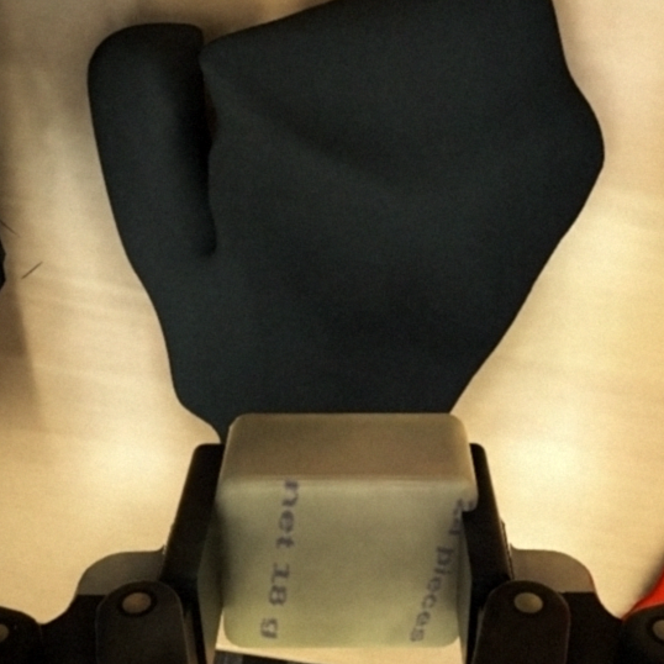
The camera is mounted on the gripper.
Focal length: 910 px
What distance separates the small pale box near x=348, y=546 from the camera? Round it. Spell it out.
Fifteen centimetres
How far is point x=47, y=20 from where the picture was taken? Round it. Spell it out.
Twenty-one centimetres
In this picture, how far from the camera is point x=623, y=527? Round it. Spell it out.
Twenty-seven centimetres
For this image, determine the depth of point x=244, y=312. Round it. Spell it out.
Twenty-one centimetres
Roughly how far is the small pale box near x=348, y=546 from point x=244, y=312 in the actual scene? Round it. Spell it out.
Eight centimetres
